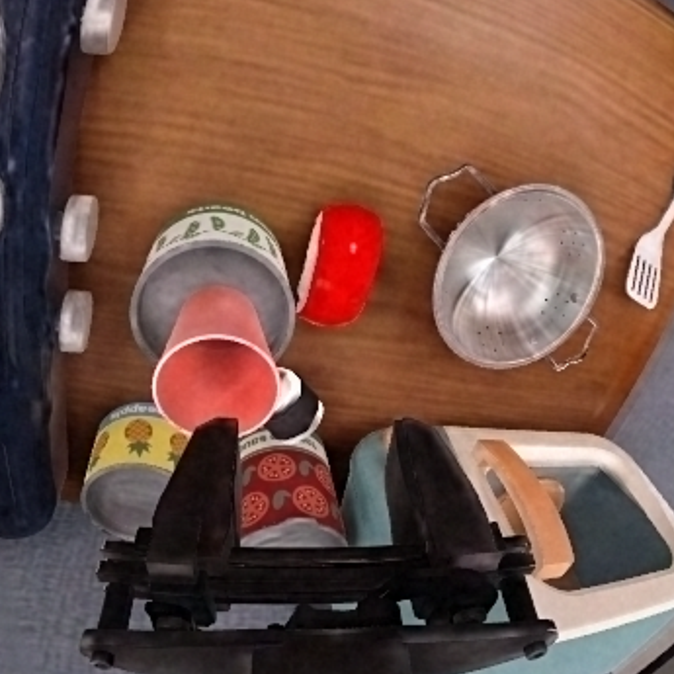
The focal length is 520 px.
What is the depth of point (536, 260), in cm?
25.2
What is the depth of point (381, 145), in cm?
22.1
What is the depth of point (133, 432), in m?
0.26
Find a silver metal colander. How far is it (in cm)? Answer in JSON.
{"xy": [477, 272], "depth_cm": 25.6}
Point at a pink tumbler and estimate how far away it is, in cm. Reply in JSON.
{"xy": [211, 346], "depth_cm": 21.6}
